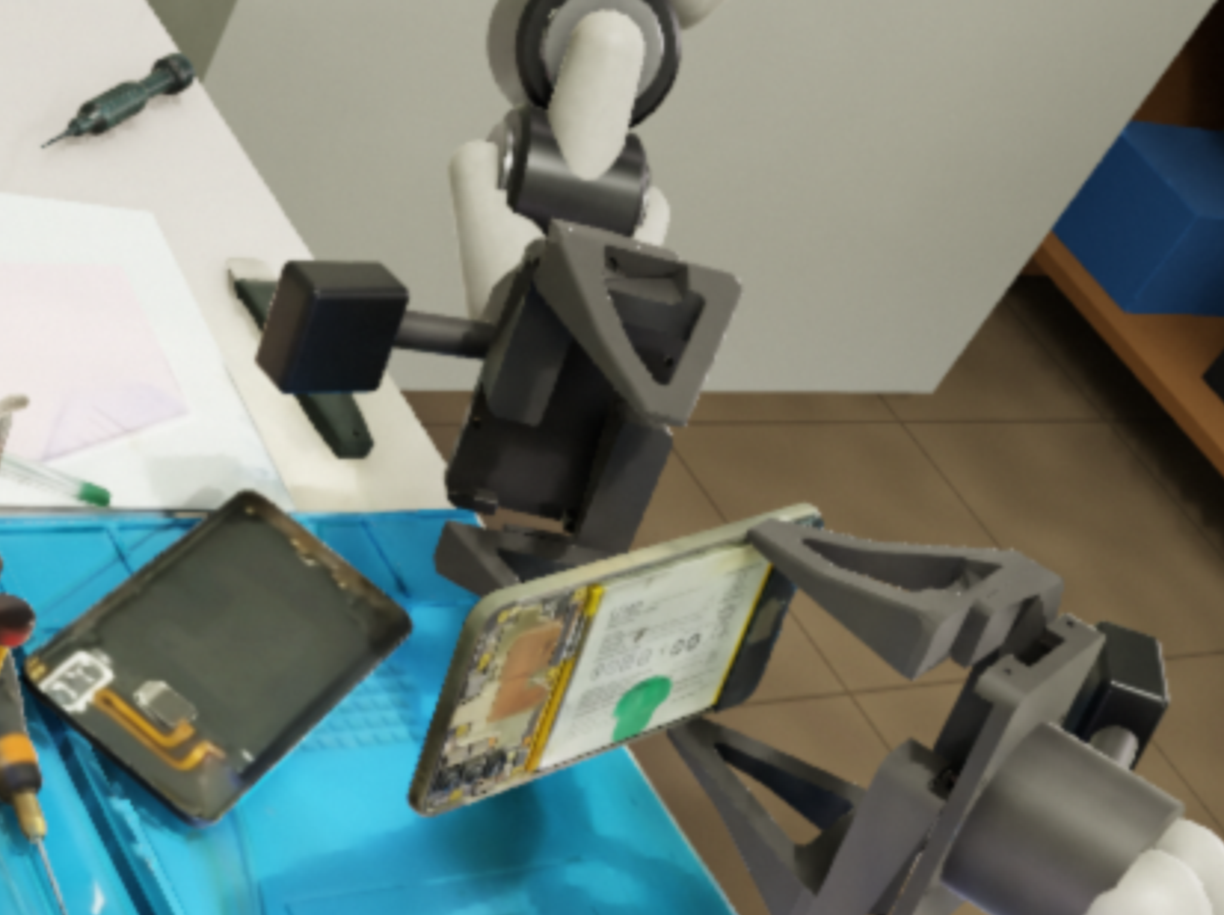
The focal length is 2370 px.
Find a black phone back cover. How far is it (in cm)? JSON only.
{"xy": [283, 602], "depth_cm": 87.2}
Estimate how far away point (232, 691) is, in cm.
82.6
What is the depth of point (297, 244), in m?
1.059
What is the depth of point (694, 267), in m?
0.776
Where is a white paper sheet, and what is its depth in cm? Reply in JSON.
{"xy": [211, 463], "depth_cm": 92.0}
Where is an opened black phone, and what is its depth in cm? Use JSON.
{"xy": [505, 726], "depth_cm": 66.9}
